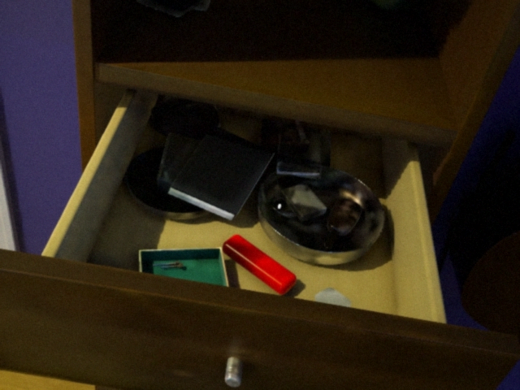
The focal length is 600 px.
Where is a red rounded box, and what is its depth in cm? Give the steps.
Location: (263, 268)
Opposite edges: (227, 240), (291, 287)
Span in pixels = sqrt((291 - 227)^2 + (287 - 240)^2) = 79 px
Physical span: about 7.3 cm
Distance = focal length * physical span / span in pixels = 600 * 7.3 / 79 = 55.4 cm
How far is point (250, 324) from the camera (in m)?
0.378
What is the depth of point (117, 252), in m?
0.533
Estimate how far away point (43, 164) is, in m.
1.160
